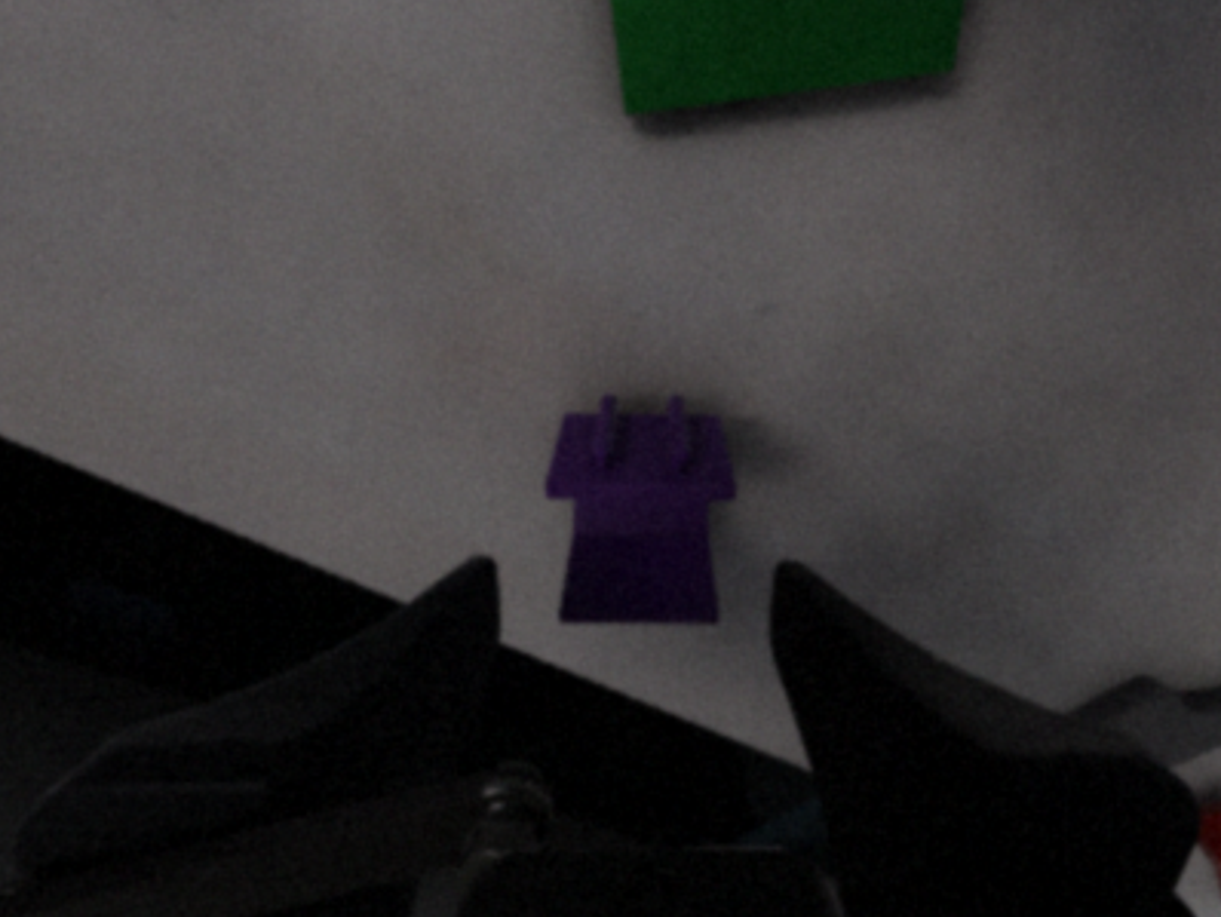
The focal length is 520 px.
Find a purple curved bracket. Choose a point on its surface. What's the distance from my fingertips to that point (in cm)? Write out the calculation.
Where the fingertips would meet: pixel (636, 597), depth ≈ 12.2 cm
Purple curved bracket: pixel (648, 565), depth ≈ 14.2 cm
Ahead = object depth - fingertip depth = 14.2 - 12.2 = 2.0 cm
Right of the fingertips ≈ 0.3 cm
Down from the fingertips ≈ -0.1 cm
Distance = √(ahead² + right² + down²) = √(2.0² + 0.3² + (-0.1)²) = 2.0 cm
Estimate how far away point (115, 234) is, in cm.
12.4
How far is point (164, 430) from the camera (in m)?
0.153
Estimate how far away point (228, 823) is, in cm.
4.7
